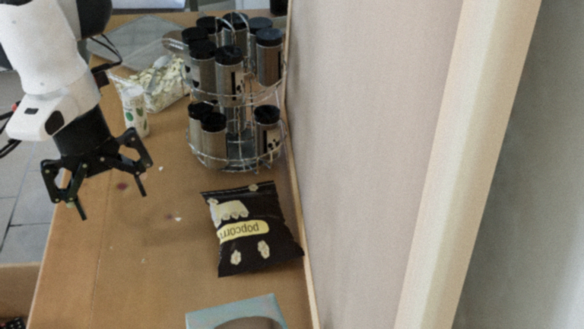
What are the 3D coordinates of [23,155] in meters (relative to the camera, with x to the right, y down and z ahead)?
(-1.023, -0.033, 2.871)

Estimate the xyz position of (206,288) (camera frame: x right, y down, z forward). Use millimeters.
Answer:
(-123, 178, 1086)

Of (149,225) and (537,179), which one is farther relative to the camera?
(149,225)

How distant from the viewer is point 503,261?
61.0cm

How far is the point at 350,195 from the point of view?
0.77 m

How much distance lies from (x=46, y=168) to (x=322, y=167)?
0.39 metres

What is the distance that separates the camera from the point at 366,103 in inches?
27.32

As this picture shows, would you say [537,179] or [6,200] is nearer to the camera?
[537,179]

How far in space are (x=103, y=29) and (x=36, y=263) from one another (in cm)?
47.2

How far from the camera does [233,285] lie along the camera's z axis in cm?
109.1

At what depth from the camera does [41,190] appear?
2692 mm

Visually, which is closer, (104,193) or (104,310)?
(104,310)

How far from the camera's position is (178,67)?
1533mm

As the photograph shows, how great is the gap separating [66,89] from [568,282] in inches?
27.21

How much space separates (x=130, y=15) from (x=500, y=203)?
4.560 ft

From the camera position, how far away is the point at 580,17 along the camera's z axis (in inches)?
17.52

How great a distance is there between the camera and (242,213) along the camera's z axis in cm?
114.8
